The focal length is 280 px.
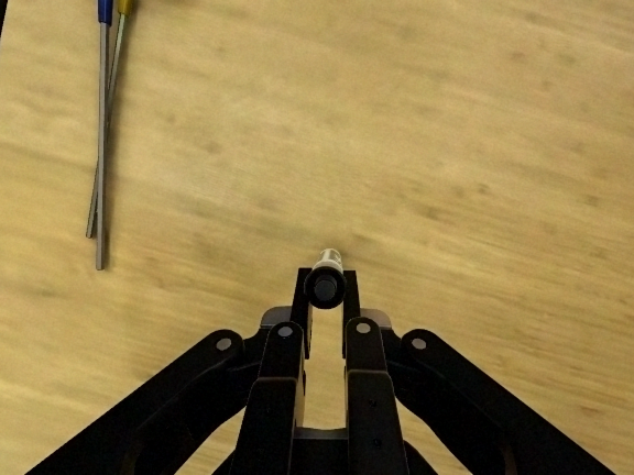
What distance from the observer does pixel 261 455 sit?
2.47 inches

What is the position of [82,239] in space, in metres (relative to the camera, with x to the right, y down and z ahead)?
(-0.202, 0.002, 0.257)

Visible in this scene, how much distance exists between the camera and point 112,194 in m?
0.253

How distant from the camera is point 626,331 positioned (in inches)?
9.07

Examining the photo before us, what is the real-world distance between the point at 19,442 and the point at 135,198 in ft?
0.822

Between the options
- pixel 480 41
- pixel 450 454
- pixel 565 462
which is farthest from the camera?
pixel 450 454

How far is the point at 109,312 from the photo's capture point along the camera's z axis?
0.260m

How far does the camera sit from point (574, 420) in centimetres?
23.8

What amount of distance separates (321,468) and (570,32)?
1.109ft

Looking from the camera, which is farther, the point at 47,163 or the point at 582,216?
the point at 47,163

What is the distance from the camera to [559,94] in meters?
0.222

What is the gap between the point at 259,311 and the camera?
0.824 ft

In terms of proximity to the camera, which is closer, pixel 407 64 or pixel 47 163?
pixel 407 64

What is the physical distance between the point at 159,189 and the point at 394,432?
10.04 inches

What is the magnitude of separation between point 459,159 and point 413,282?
110 millimetres

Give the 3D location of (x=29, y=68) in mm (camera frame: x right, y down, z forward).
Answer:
(-239, -141, 251)

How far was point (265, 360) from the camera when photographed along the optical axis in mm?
89

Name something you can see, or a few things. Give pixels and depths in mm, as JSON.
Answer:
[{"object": "wrench", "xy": [123, 3], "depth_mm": 232}]
